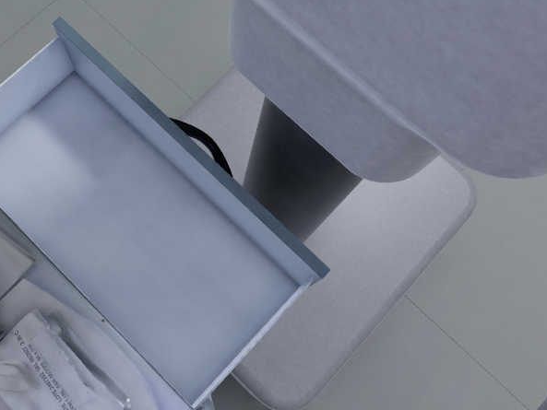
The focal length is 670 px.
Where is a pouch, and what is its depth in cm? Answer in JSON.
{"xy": [65, 330], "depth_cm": 53.3}
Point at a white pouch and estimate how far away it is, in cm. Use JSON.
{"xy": [34, 326], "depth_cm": 52.9}
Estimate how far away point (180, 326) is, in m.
0.659
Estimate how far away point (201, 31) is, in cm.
148.6
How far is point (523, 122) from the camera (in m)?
0.255
